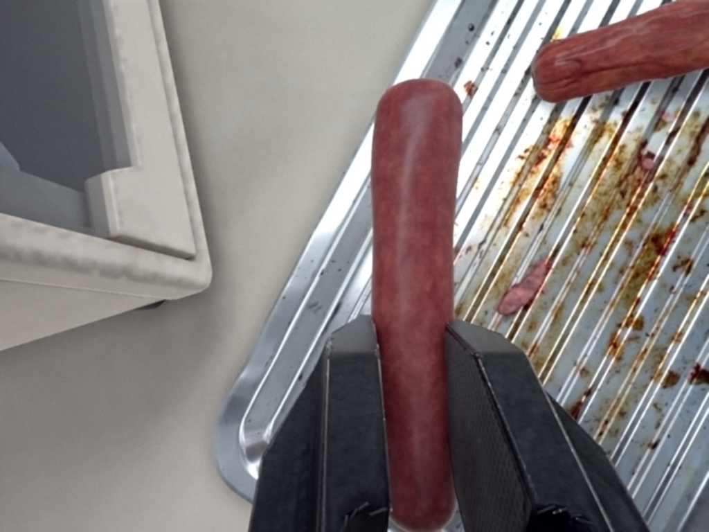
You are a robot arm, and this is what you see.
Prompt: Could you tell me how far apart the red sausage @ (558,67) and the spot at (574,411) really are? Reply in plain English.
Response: The direct distance between the red sausage @ (558,67) and the spot at (574,411) works out to 0.091 meters.

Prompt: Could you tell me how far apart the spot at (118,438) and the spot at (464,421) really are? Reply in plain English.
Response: The direct distance between the spot at (118,438) and the spot at (464,421) works out to 0.141 meters.

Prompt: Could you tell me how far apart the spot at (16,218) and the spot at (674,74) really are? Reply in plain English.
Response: The direct distance between the spot at (16,218) and the spot at (674,74) works out to 0.155 meters.

